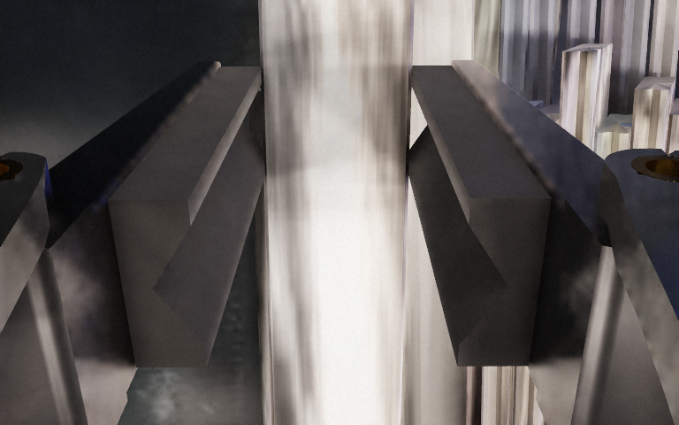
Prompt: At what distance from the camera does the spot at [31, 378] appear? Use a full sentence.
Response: Measured from the camera, the spot at [31, 378] is 5.3 centimeters away.

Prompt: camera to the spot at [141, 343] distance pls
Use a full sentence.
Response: Looking through the camera, the spot at [141, 343] is about 6.7 centimeters away.

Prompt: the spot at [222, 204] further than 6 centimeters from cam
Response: Yep.

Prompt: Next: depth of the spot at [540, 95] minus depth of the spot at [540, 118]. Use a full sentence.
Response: Along the optical axis, the spot at [540, 95] is offset behind the spot at [540, 118] by 8.2 centimeters.

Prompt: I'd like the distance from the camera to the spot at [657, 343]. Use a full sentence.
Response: Along the camera's viewing axis, the spot at [657, 343] is 3.4 centimeters out.

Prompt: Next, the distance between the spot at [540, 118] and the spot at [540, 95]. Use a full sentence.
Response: The vector from the spot at [540, 118] to the spot at [540, 95] has a length of 8.8 centimeters.

